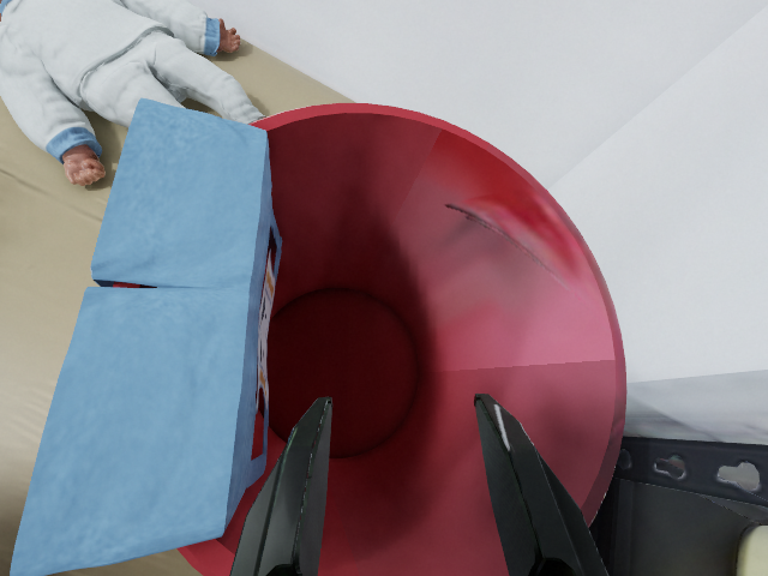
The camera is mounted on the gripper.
Lateral offset, tool tip to the spot at [625, 473]? Use a full sentence.
Answer: The side-to-side move that centers the gripper on the spot at [625, 473] is 6.7 inches to the right.
Where's the spot at [533, 336] relative to the claw, left or right? Use a full sentence.
Answer: In this image, the spot at [533, 336] sits on the gripper's right.
Are the gripper fingertips closer than 5.7 inches to the spot at [369, 167]? (yes/no)
Answer: no
Does the TCP fall short of the spot at [533, 336] after 8 inches along its heading? (yes/no)
Answer: no
what is distance of the spot at [625, 473] to the camera
Use a full sentence.
Answer: The depth at the spot at [625, 473] is 10.1 inches.
